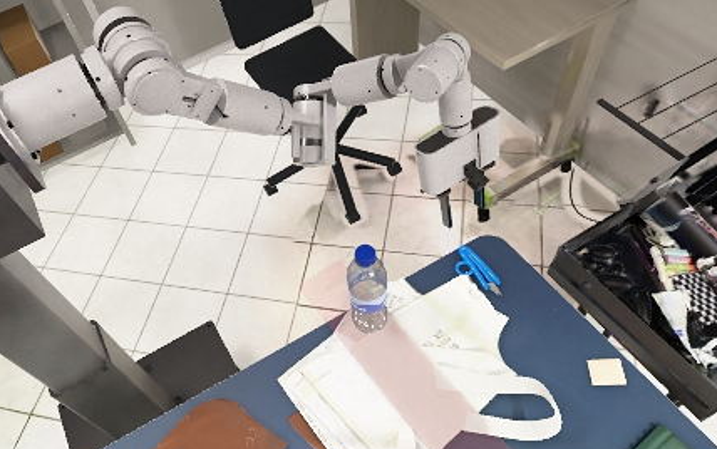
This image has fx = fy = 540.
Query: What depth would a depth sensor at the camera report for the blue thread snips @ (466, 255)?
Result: 104.5 cm
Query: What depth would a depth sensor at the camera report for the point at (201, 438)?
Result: 85.6 cm
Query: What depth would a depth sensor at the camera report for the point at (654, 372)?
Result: 123.9 cm
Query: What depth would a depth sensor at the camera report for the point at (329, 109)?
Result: 96.8 cm
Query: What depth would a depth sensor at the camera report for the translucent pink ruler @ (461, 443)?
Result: 83.8 cm
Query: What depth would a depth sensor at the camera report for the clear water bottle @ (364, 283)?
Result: 82.0 cm
